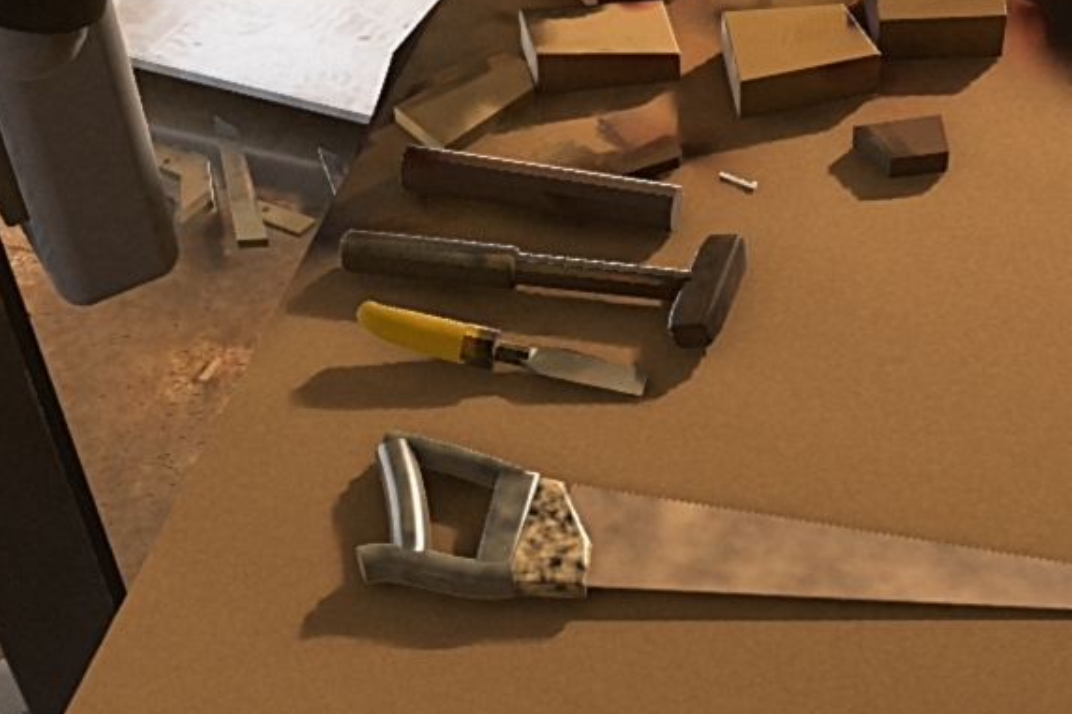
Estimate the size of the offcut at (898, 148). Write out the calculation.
Physical span ≈ 6.4 cm
Edge pixels: (862, 154), (946, 142)
Apparent span = √((946 − 862)² + (154 − 142)²) = 85 px
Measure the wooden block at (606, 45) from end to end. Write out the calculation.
Physical span ≈ 12.2 cm
Edge pixels: (525, 52), (674, 40)
Apparent span = √((674 − 525)² + (52 − 40)²) = 149 px
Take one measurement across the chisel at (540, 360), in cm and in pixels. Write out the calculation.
Physical span ≈ 21.2 cm
Edge pixels: (358, 318), (644, 384)
Apparent span = √((644 − 358)² + (384 − 318)²) = 294 px
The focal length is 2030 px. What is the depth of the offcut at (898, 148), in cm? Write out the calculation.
Depth = focal length × physical span ÷ apparent span = 2030 × 6.4 ÷ 85 = 152.8 cm
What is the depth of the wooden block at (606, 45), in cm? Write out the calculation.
Depth = focal length × physical span ÷ apparent span = 2030 × 12.2 ÷ 149 = 166.2 cm
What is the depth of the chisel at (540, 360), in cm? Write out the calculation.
Depth = focal length × physical span ÷ apparent span = 2030 × 21.2 ÷ 294 = 146.4 cm
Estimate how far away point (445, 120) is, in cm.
163.0
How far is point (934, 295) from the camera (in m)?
1.48
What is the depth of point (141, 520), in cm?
244.9
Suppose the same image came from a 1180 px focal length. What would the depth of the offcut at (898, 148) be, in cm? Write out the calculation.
Depth = focal length × physical span ÷ apparent span = 1180 × 6.4 ÷ 85 = 88.8 cm
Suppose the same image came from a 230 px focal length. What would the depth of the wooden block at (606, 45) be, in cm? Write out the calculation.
Depth = focal length × physical span ÷ apparent span = 230 × 12.2 ÷ 149 = 18.8 cm
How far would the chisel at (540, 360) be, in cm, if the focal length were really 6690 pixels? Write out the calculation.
Depth = focal length × physical span ÷ apparent span = 6690 × 21.2 ÷ 294 = 482.4 cm
